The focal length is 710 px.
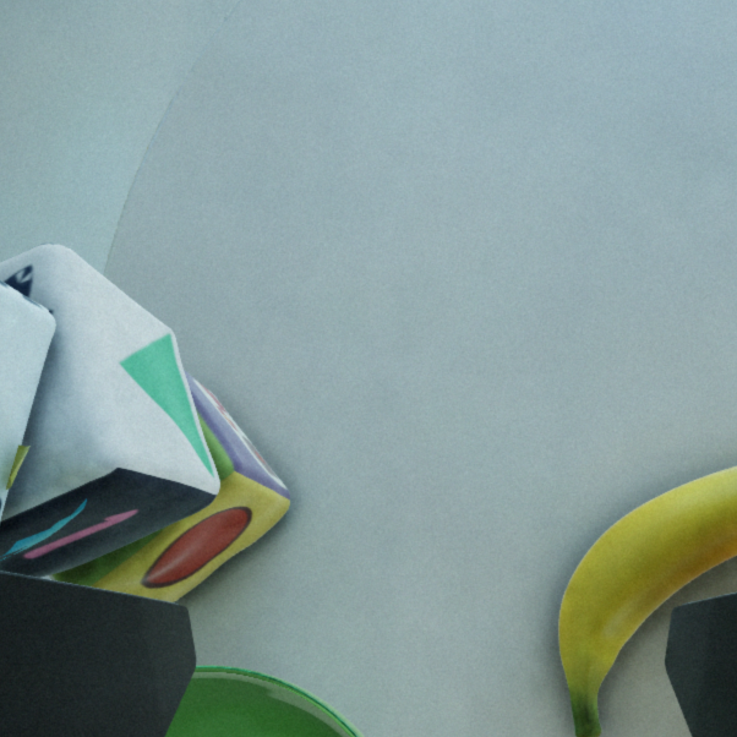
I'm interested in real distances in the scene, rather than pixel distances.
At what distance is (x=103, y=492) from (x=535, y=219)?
26.6 cm

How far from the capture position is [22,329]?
194 millimetres

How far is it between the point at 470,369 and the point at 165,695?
0.887 ft

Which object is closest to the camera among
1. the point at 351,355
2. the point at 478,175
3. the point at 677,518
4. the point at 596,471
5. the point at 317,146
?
the point at 677,518

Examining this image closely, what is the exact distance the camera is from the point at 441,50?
16.92 inches

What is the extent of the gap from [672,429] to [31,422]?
26.8cm

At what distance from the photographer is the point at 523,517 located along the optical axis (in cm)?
32.6

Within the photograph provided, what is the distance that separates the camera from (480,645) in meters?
0.310

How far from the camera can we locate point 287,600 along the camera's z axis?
1.094ft

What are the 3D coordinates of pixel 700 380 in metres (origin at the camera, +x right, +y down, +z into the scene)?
(0.164, 0.006, 0.332)

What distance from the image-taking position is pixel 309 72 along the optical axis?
17.37 inches

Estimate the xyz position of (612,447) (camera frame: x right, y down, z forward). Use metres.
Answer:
(0.118, 0.038, 0.329)

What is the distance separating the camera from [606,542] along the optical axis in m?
0.285

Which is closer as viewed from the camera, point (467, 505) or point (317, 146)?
point (467, 505)

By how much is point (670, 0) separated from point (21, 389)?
0.415 metres

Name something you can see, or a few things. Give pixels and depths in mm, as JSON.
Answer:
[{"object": "yellow banana", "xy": [689, 516], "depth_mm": 273}]

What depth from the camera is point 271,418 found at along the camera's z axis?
1.205 feet

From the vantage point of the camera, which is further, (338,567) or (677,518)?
(338,567)
